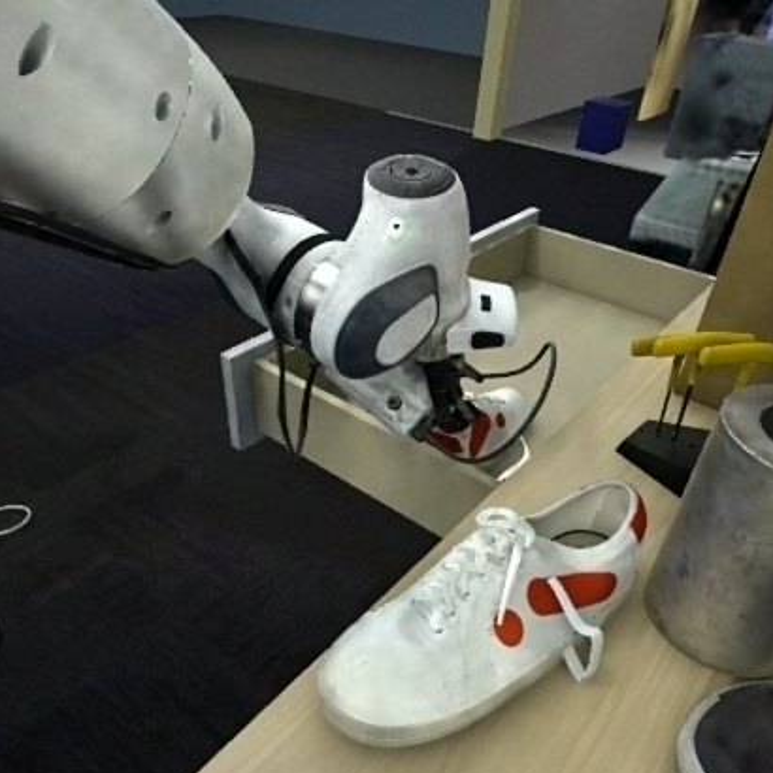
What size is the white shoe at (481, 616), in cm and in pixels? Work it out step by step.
Physical size: about 21.8 cm
Endpoints: (318, 681), (640, 553)
Size in the image = sqrt((640 - 318)^2 + (681 - 553)^2) = 347 px
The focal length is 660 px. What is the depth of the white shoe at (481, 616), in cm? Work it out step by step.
Distance = focal length * physical size / size in the image = 660 * 21.8 / 347 = 41.5 cm
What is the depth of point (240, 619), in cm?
149.4
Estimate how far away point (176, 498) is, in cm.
179.3
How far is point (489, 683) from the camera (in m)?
0.375
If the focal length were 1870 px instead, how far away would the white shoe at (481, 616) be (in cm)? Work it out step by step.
Distance = focal length * physical size / size in the image = 1870 * 21.8 / 347 = 117.5 cm
